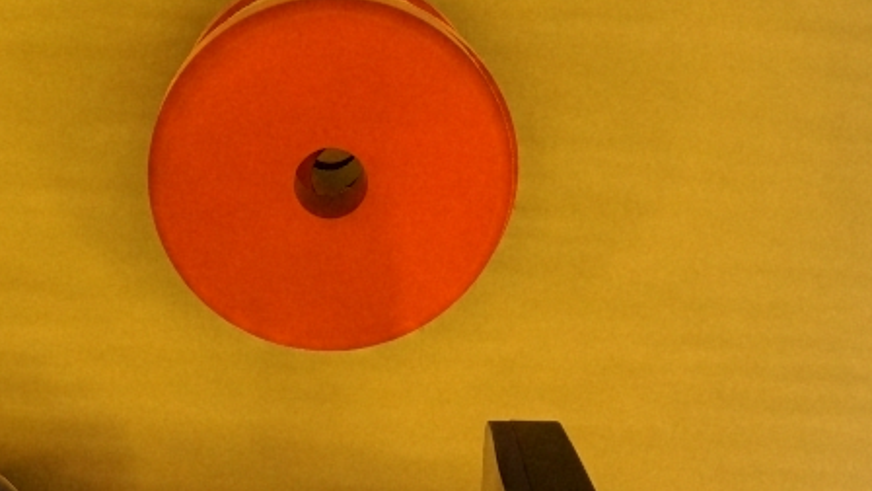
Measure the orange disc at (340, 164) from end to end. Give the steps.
Actual size ≈ 3.8 cm
Edge pixels: (165, 252), (492, 89)
Size in pixels = √((492 − 165)² + (252 − 89)²) = 365 px
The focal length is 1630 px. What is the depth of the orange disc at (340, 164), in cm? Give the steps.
Depth = focal length × actual size / size in pixels = 1630 × 3.8 / 365 = 17.0 cm
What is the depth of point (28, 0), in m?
0.201
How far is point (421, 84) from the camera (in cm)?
16.5
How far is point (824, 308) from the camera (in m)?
0.211
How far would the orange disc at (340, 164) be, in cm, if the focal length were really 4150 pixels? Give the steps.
Depth = focal length × actual size / size in pixels = 4150 × 3.8 / 365 = 43.2 cm
